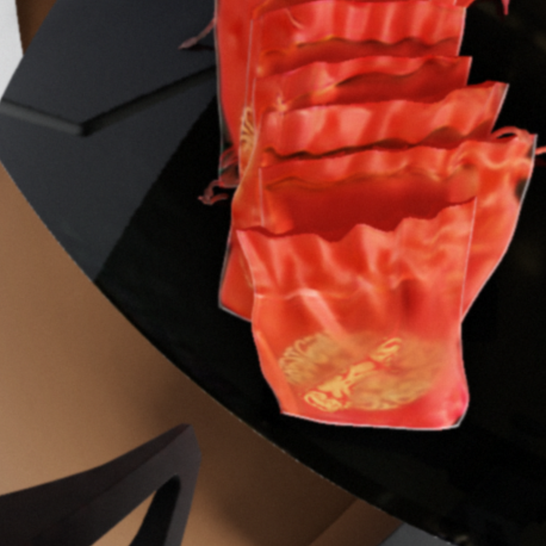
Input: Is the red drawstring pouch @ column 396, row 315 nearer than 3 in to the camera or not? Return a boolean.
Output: false
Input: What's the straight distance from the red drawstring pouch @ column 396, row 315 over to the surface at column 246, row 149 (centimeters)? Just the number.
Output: 10.6
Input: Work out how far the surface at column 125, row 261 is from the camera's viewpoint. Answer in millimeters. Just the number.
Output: 274
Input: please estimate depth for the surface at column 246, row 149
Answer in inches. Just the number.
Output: 8.1
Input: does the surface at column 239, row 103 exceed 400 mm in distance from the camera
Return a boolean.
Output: false
